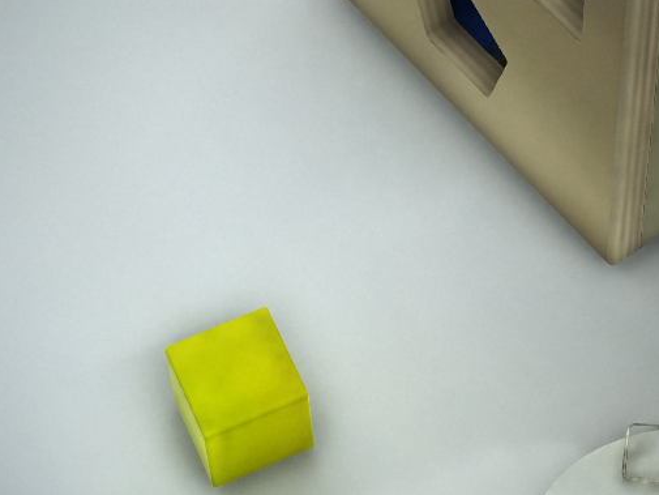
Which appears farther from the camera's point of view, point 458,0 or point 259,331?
point 458,0

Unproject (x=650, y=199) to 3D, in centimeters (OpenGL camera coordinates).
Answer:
(8.7, 1.3, -73.5)

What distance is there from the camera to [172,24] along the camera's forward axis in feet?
2.639

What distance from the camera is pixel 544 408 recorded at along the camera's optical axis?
729mm

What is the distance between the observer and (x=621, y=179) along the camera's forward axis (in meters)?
0.715

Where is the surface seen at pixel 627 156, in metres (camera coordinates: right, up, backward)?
(0.077, 0.024, -0.707)

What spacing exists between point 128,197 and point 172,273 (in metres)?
0.029

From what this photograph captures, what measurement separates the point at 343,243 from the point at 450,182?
0.036 meters

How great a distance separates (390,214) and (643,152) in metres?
0.086

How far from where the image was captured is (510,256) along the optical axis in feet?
2.478

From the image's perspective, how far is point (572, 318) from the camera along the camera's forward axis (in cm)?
74.4

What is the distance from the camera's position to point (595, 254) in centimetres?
75.5

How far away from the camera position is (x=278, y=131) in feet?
2.565

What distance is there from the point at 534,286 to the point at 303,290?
0.064 metres

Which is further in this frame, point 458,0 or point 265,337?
point 458,0

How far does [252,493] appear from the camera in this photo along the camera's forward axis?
2.360ft
